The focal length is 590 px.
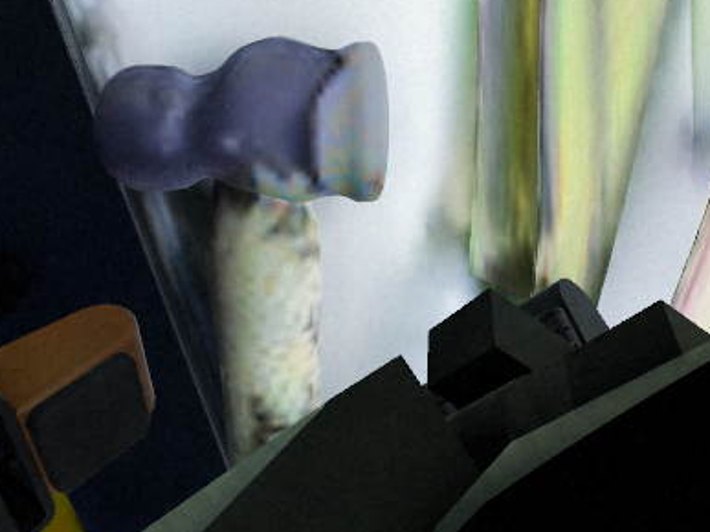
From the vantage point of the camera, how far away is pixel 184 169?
0.355ft

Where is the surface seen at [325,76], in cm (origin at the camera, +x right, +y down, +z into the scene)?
(-0.6, -3.5, 10.9)

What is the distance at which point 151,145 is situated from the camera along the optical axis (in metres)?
0.102

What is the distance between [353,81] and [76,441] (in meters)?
0.083

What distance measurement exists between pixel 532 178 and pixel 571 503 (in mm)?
129

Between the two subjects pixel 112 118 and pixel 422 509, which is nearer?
pixel 422 509

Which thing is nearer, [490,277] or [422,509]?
[422,509]

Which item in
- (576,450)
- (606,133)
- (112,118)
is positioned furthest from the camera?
(606,133)

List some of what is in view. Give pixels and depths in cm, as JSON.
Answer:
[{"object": "hammer", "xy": [272, 149], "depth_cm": 10.8}]

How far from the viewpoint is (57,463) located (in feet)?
0.345

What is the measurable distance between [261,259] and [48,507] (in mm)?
62

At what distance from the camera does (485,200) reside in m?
0.140

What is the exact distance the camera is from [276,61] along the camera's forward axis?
0.107 metres

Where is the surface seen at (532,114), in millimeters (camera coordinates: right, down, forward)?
(40, -35, 137)

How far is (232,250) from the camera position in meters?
0.119

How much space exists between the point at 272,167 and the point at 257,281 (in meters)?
0.025

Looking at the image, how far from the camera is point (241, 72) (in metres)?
0.106

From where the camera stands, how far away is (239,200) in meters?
0.116
